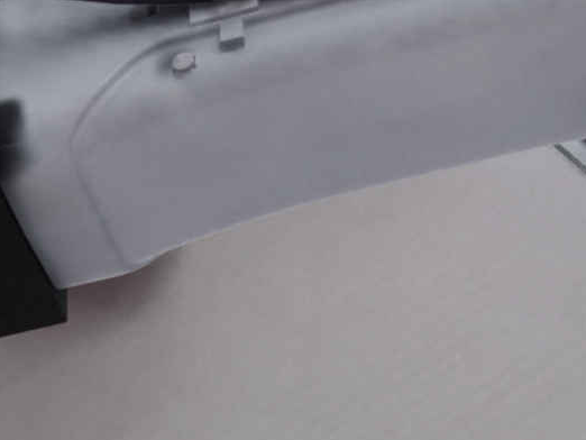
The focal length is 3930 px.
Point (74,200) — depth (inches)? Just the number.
34.4
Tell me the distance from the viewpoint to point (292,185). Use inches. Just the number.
34.8
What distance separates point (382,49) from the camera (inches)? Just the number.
33.7
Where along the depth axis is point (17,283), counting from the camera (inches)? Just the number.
35.0
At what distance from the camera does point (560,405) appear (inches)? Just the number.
47.6
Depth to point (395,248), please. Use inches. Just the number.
49.3
